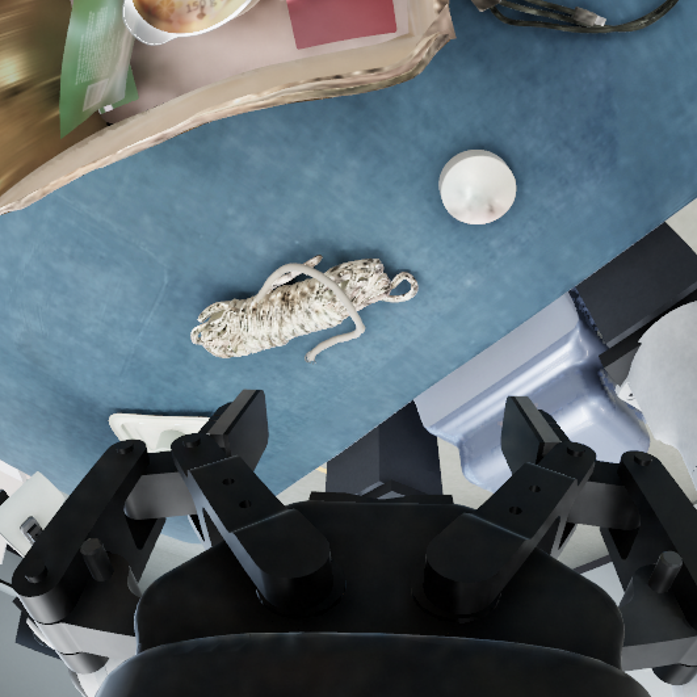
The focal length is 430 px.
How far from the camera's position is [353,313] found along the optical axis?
323mm

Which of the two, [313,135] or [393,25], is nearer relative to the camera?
[393,25]

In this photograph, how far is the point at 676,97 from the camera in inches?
8.24

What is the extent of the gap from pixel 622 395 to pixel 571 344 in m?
0.086

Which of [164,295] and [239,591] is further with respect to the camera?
[164,295]

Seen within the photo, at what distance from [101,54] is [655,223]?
0.414 meters

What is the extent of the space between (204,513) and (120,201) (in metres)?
0.313

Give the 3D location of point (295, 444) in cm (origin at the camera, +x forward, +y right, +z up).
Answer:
(52.7, -6.7, -11.9)

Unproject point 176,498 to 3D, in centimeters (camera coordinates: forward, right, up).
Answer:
(10.4, -4.7, -3.9)

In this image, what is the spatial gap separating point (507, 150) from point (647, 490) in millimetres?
259

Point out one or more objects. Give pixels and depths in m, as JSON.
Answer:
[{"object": "green sachet", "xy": [88, 83], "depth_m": 0.173}, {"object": "red rectangle", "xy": [336, 1], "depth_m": 0.199}]

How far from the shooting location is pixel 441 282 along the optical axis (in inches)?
13.79

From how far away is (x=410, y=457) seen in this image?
2.180 ft

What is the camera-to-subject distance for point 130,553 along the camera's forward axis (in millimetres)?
85

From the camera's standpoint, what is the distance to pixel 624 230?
29.5 centimetres

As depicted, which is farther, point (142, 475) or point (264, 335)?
point (264, 335)

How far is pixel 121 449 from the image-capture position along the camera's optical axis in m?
0.100

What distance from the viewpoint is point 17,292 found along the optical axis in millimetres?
370
